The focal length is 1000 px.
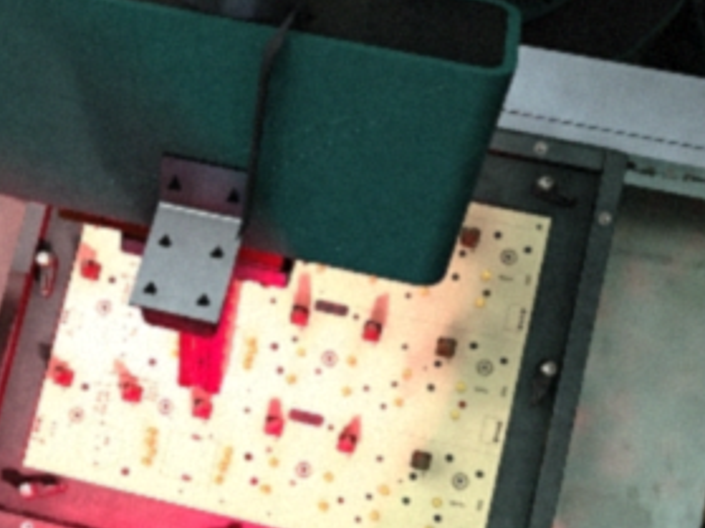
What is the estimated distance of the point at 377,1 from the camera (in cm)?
28.9

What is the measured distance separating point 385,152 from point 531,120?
224mm

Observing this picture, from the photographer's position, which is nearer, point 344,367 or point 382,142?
point 382,142

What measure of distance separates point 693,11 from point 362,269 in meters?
0.957

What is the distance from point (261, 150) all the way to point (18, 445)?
239 millimetres

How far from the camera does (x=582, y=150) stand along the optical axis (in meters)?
0.479

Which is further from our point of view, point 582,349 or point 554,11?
point 554,11

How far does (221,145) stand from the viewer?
28.9 centimetres

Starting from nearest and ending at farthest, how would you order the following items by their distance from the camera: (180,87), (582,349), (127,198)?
(180,87)
(127,198)
(582,349)

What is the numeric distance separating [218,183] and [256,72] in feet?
0.121

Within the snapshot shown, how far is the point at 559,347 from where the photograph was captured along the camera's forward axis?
46.7 centimetres

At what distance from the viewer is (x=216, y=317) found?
0.286 metres

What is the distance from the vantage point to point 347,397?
459 mm

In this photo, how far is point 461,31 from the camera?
282 millimetres

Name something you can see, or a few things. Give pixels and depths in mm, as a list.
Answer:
- dark grey carrier tray (29, 324): 463 mm

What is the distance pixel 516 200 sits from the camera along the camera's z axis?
1.581 ft

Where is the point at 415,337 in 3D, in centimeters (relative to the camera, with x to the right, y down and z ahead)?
(2.8, 3.4, 46.6)

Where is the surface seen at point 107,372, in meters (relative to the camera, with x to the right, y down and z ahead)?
(-0.116, 0.051, 0.459)
